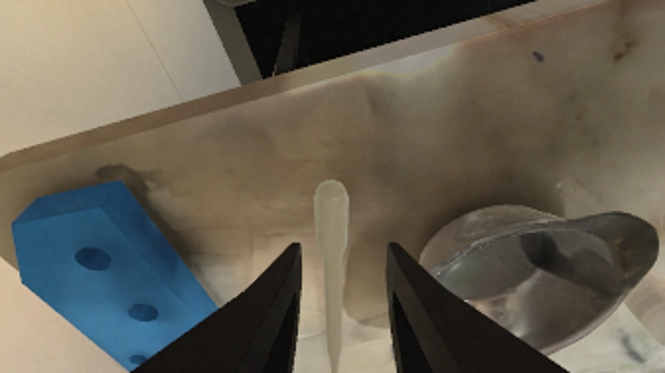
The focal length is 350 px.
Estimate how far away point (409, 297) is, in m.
0.080
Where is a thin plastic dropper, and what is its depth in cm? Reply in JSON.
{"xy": [328, 206], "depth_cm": 12.4}
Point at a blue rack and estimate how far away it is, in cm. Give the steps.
Location: (95, 263)
Opposite edges: (54, 309), (159, 229)
Size in the image = sqrt((159 - 54)^2 + (309 - 229)^2) = 132 px
Physical size ≈ 5.1 cm
Depth = focal length * physical size / size in the image = 350 * 5.1 / 132 = 13.5 cm
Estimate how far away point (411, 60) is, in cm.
11.2
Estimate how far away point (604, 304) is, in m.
0.148
